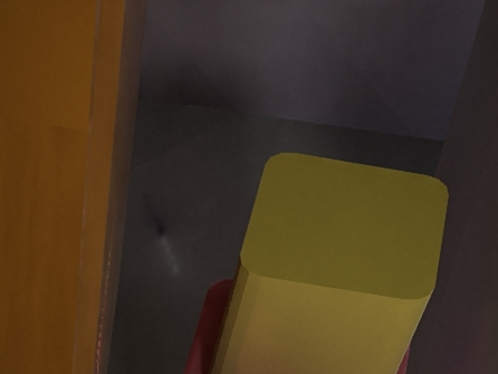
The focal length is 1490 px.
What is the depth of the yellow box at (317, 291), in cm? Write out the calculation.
Physical size ~ 15.1 cm
Edges: (235, 269), (419, 319)
Apparent size = sqrt((419 - 235)**2 + (319 - 269)**2) = 191 px
Depth = focal length * physical size / apparent size = 1490 * 15.1 / 191 = 117.8 cm
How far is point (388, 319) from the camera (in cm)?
117.1
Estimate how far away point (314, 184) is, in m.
1.217
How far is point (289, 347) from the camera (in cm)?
120.9
